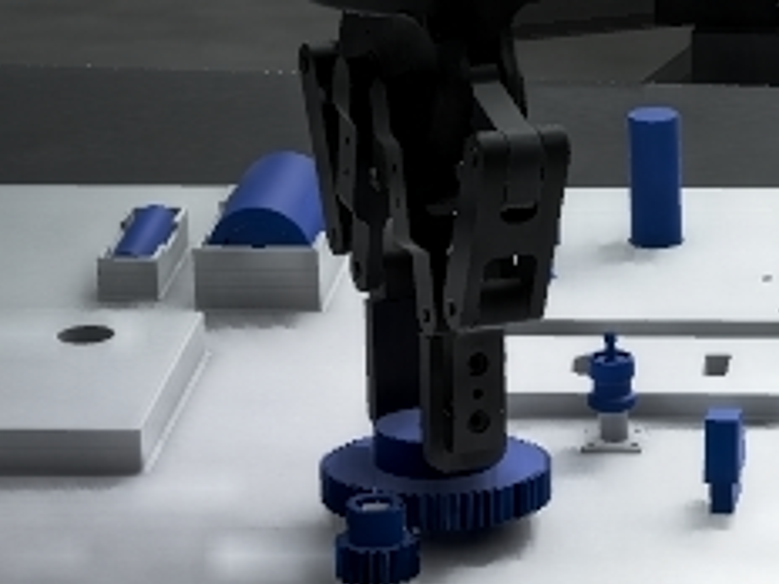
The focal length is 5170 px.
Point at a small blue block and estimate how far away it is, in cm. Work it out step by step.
Position in the image: (720, 448)
Opposite edges: (723, 409), (723, 513)
Size in pixels = 513 − 409 = 104 px
Physical size ≈ 2.9 cm
Depth = focal length × physical size ÷ size in pixels = 5170 × 2.9 ÷ 104 = 144.2 cm
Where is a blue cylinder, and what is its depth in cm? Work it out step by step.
Position in the image: (656, 149)
Opposite edges: (654, 107), (654, 247)
Size in pixels = 247 − 107 = 140 px
Physical size ≈ 4.4 cm
Depth = focal length × physical size ÷ size in pixels = 5170 × 4.4 ÷ 140 = 162.5 cm
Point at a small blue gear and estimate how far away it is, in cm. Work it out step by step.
Position in the image: (371, 552)
Opposite edges: (336, 542), (418, 542)
Size in pixels = 418 − 336 = 82 px
Physical size ≈ 2.2 cm
Depth = focal length × physical size ÷ size in pixels = 5170 × 2.2 ÷ 82 = 138.7 cm
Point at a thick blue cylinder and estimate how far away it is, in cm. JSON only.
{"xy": [287, 192], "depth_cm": 159.3}
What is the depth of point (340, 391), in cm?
151.7
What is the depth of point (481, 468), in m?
1.398
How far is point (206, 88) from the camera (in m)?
1.837
